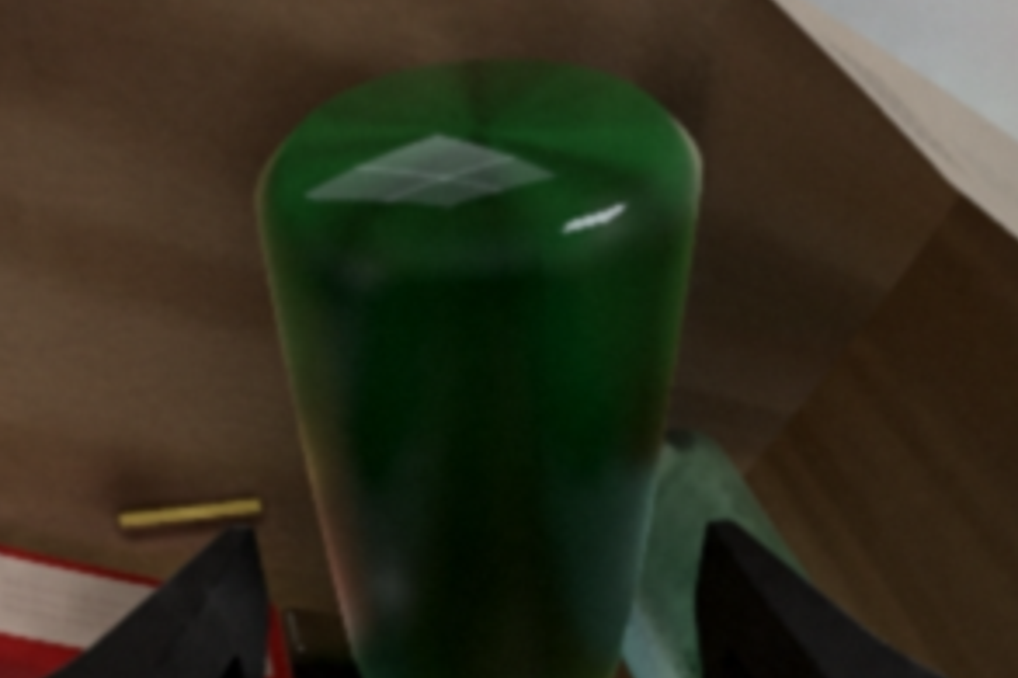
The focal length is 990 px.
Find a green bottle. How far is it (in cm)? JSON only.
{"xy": [422, 245], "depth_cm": 8.4}
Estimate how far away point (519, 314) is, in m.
0.09
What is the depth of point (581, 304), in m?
0.09
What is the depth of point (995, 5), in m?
0.08
